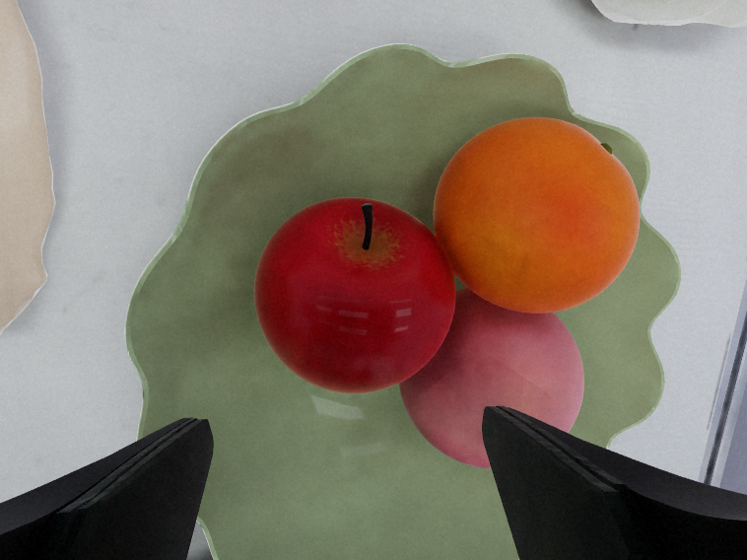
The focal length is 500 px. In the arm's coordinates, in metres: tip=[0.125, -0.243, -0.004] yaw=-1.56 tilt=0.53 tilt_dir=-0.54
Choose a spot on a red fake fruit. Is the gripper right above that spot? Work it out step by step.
Red fake fruit: at (395, 295)
Spot straight below the gripper: (317, 362)
Error right in the picture ≈ 0.026 m
Error up in the picture ≈ 0.023 m
Picture right, in the arm's axes = (cos(yaw), sin(yaw)) = (cos(-1.56), sin(-1.56)) = (0.011, -1.000)
Picture up, in the arm's axes = (-sin(yaw), cos(yaw)) = (1.000, 0.011)
Move = error right × picture right + error up × picture up = 0.026 × (0.011, -1.000) + 0.023 × (1.000, 0.011) = (0.023, -0.026) m
Target = tip + move = (0.125, -0.243) + (0.023, -0.026) = (0.148, -0.269) m
Length of the move = √(0.023² + (-0.026)²) = 0.035 m
Lined up (within 0.02 m)? 0.035 ≥ 0.02, so no
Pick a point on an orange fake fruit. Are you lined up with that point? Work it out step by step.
Orange fake fruit: at (523, 214)
Spot straight below the gripper: (317, 362)
Error right in the picture ≈ 0.067 m
Error up in the picture ≈ 0.047 m
Picture right, in the arm's axes = (cos(yaw), sin(yaw)) = (cos(-1.56), sin(-1.56)) = (0.011, -1.000)
Picture up, in the arm's axes = (-sin(yaw), cos(yaw)) = (1.000, 0.011)
Move = error right × picture right + error up × picture up = 0.067 × (0.011, -1.000) + 0.047 × (1.000, 0.011) = (0.048, -0.066) m
Target = tip + move = (0.125, -0.243) + (0.048, -0.066) = (0.173, -0.309) m
Length of the move = √(0.048² + (-0.066)²) = 0.082 m
Lined up (within 0.02 m)? 0.082 ≥ 0.02, so no
